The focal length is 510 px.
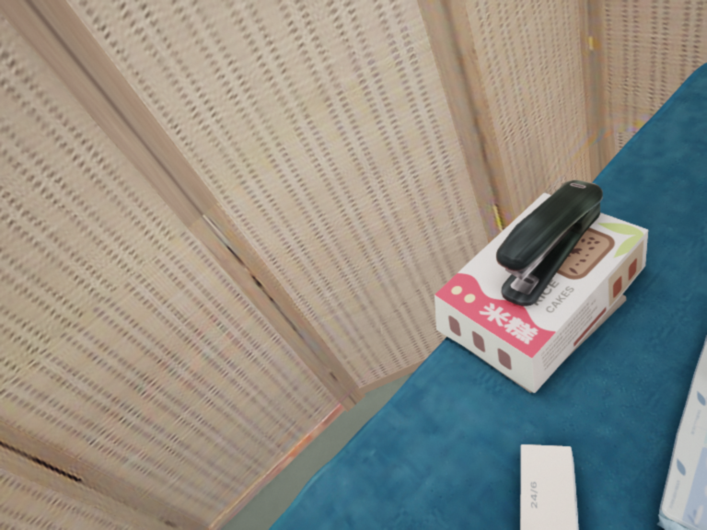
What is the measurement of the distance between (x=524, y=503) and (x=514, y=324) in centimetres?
14.0

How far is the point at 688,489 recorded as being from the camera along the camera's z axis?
1.125ft

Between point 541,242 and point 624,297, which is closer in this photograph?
point 541,242

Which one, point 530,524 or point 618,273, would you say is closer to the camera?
point 530,524

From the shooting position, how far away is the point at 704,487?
0.341 m

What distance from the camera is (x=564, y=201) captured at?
0.449 meters

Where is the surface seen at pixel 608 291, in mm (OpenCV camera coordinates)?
(226, 23, 452)

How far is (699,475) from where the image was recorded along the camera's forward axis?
0.346 meters

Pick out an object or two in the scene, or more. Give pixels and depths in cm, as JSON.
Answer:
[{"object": "small white box", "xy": [552, 477], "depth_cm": 38.0}, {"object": "black stapler", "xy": [536, 247], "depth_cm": 42.4}]

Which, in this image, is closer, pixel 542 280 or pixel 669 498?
pixel 669 498

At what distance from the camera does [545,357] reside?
427mm

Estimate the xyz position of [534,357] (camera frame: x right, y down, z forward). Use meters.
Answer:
(0.147, 0.075, 0.413)

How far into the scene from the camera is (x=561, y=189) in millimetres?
463

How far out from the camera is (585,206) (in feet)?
1.468

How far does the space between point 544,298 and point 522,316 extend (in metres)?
0.026

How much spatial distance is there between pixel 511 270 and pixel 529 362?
0.078 m

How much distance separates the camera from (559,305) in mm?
434

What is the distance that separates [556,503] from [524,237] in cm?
20.5
